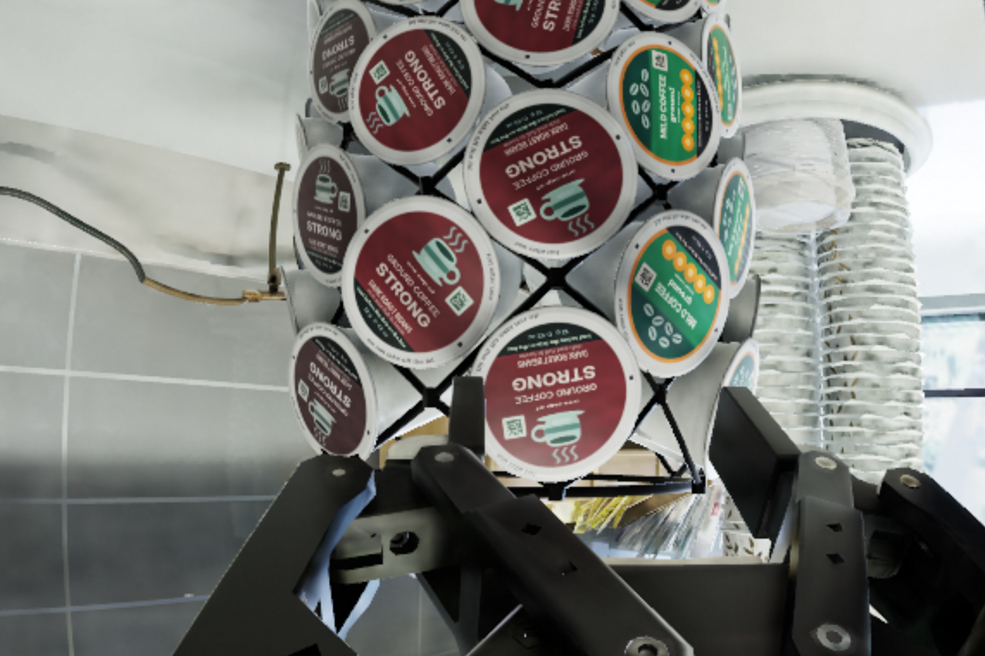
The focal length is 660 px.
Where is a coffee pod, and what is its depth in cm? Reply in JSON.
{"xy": [568, 394], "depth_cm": 18.0}
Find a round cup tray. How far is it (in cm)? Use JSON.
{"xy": [908, 137], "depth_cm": 37.2}
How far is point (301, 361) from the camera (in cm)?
22.5
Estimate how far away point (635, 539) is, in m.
1.007
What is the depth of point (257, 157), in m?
0.561
